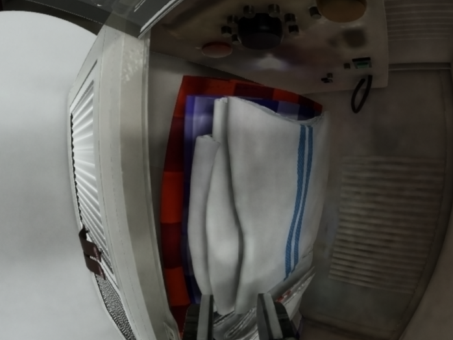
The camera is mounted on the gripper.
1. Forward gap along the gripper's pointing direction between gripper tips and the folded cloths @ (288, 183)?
2.9 cm.
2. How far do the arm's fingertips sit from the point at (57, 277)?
39.6 cm.
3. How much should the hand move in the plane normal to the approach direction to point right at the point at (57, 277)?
Left 32.3 cm, then down 15.3 cm.
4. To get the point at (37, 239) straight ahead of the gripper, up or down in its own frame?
Down.
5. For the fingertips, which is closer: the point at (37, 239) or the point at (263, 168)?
The point at (263, 168).
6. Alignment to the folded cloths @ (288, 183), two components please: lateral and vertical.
Right 3.5 cm, then up 6.9 cm.
